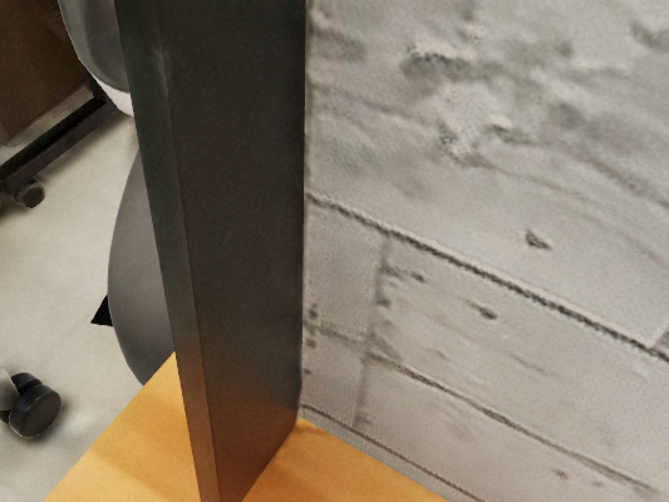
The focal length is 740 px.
> Guess how far the surface at (625, 242) is from the lens. [mm]
Somewhere near 148 mm.
> i need the depth for the surface at (181, 352)
[mm]
Its depth is about 183 mm.
> Under 400 mm from the camera, the surface at (426, 175)?
Yes.
> For the log: distance between the surface at (625, 242) and the surface at (426, 175), in mm?
It's about 44 mm.
